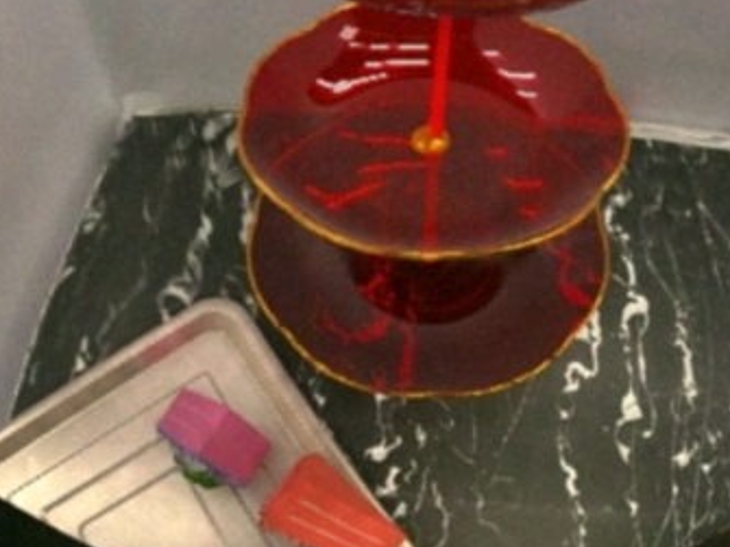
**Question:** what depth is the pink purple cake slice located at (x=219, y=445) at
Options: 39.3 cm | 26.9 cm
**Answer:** 26.9 cm

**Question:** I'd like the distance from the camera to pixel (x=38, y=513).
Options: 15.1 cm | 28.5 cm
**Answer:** 28.5 cm

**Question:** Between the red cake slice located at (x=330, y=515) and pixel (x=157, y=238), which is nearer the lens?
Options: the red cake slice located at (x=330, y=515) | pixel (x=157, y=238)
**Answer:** the red cake slice located at (x=330, y=515)

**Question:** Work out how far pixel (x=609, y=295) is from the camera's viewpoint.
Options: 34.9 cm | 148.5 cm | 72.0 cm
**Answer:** 34.9 cm

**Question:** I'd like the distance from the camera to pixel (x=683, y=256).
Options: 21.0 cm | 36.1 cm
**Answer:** 36.1 cm

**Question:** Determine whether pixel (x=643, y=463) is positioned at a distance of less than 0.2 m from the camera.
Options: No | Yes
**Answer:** No

